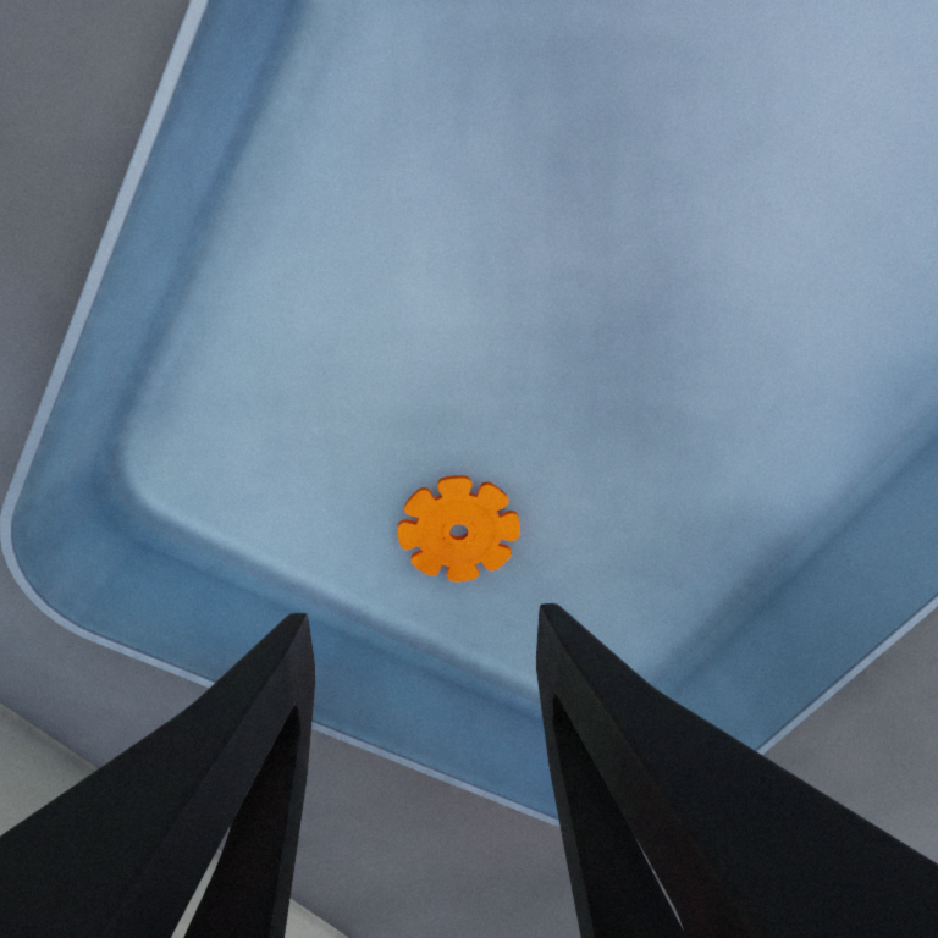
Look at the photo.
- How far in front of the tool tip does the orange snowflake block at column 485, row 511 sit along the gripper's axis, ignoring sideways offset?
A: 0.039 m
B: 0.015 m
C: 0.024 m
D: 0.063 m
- D
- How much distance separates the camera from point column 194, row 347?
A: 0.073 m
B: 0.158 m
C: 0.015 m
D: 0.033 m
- B
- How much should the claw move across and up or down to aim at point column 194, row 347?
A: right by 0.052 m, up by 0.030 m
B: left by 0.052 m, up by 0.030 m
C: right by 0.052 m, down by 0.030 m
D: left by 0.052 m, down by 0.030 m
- B
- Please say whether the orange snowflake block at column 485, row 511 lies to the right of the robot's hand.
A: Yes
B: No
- A
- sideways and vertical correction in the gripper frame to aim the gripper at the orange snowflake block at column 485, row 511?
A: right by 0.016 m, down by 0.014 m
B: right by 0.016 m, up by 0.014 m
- A
